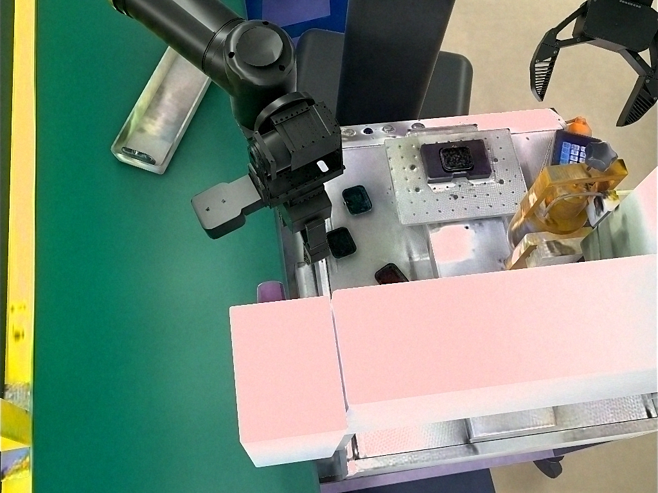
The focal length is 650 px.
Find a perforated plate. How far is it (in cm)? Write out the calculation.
Position in the image: (412, 178)
Opposite edges: (392, 183), (521, 169)
Apparent size = √((521 - 392)² + (183 - 169)²) = 130 px
Physical size ≈ 20.2 cm
Distance = focal length · physical size / apparent size = 650 · 20.2 / 130 = 101.0 cm
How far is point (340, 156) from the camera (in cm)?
72.4
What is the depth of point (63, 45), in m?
1.047
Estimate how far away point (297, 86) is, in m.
1.630
